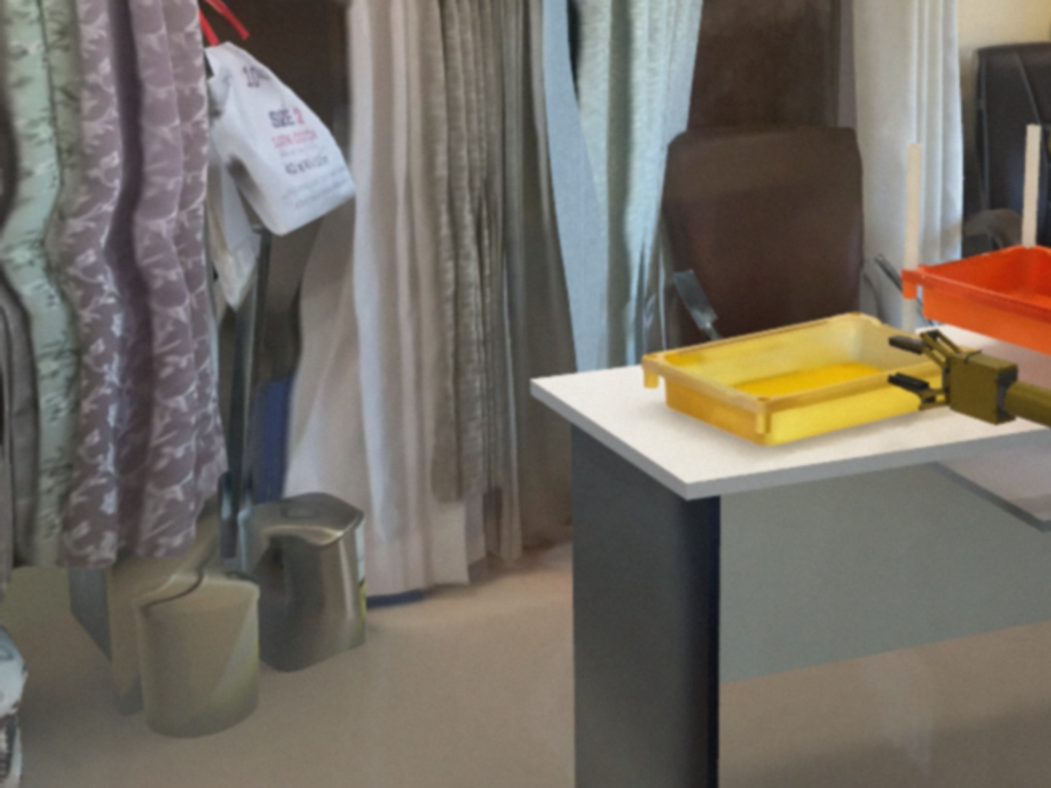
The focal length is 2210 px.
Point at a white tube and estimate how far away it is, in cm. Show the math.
Pixel: (1034, 145)
Edges: (1028, 246), (1034, 125)
Size in the image = sqrt((1034 - 1028)^2 + (246 - 125)^2) = 121 px
Real size: about 20.8 cm
Distance from the camera = focal length * real size / size in the image = 2210 * 20.8 / 121 = 379.9 cm
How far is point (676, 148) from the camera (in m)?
4.587
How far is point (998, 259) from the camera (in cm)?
372.5
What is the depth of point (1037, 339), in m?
3.415
